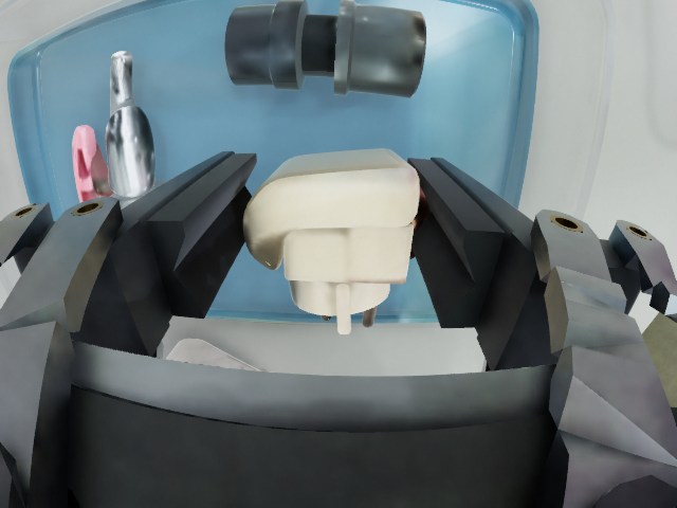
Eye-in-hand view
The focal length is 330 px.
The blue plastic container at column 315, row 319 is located 8.3 cm from the end effector's fingertips.
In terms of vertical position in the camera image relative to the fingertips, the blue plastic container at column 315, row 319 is further down.
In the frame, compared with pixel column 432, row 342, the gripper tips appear higher.
